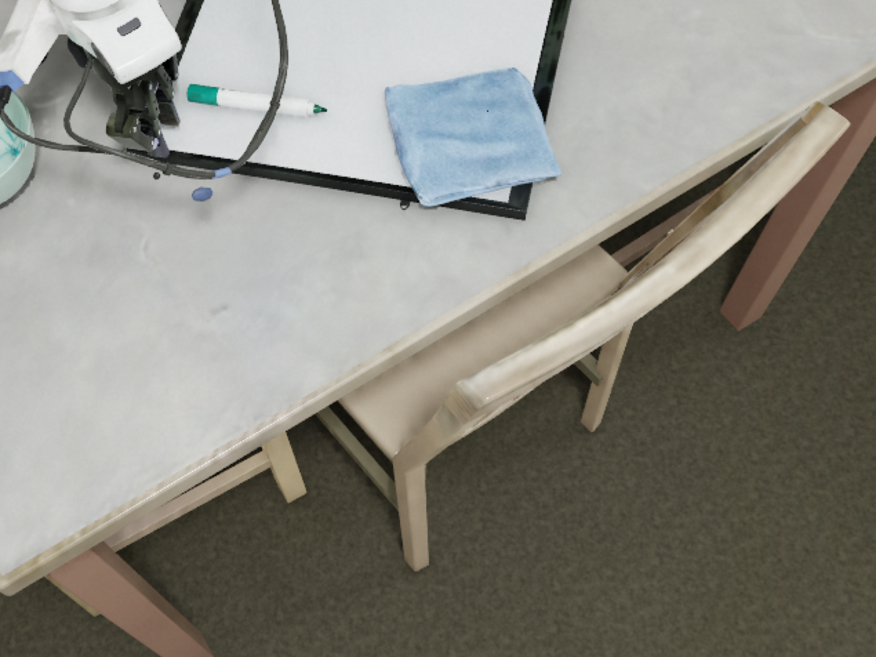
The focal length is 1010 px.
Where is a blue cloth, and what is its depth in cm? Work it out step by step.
Position in the image: (428, 124)
Edge pixels: (396, 149), (541, 115)
Span in the image = sqrt((541 - 396)^2 + (149 - 115)^2) = 149 px
True span: about 15.5 cm
Depth = focal length * true span / span in the image = 1010 * 15.5 / 149 = 105.1 cm
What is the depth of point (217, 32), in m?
1.152
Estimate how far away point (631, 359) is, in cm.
176.6
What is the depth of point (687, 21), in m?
1.105
